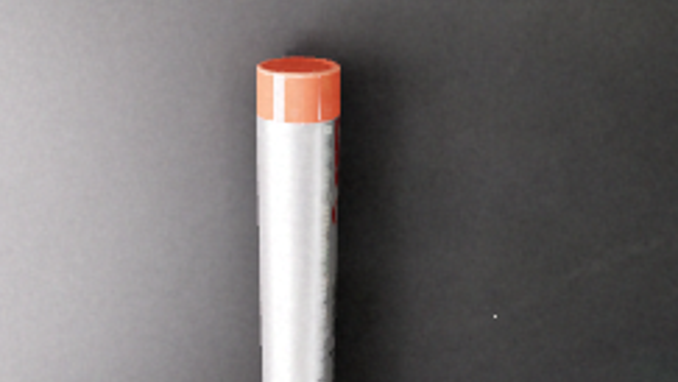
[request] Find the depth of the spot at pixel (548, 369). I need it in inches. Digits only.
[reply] 6.8
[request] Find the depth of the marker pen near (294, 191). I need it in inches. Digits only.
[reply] 5.2
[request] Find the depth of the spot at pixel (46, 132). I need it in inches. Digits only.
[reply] 5.6
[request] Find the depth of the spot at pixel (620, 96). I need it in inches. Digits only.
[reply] 5.7
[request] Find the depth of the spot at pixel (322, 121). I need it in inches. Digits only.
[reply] 5.0
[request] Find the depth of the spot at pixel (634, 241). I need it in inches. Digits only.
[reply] 6.3
